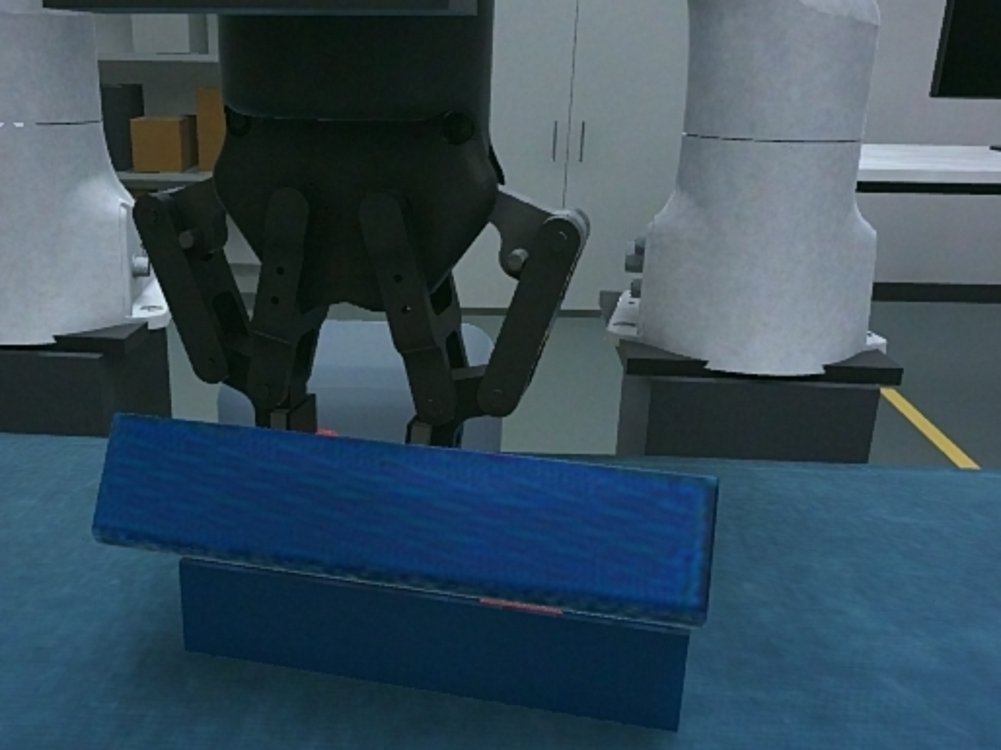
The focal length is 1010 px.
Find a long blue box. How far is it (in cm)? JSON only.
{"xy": [349, 523], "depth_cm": 25.5}
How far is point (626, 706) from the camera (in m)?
0.298
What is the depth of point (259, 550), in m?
0.259
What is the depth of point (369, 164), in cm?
27.7
